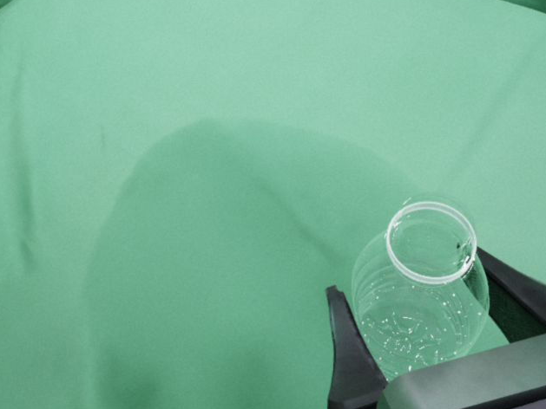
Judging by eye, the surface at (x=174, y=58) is 56.9 centimetres from the camera.
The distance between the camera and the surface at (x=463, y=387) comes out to 12.1 centimetres.
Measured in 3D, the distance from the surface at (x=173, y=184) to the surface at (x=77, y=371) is 18.2 centimetres.
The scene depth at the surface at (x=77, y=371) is 42.2 centimetres.
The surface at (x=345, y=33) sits 54.8 centimetres from the camera.
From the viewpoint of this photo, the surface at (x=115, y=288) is 45.1 centimetres away.
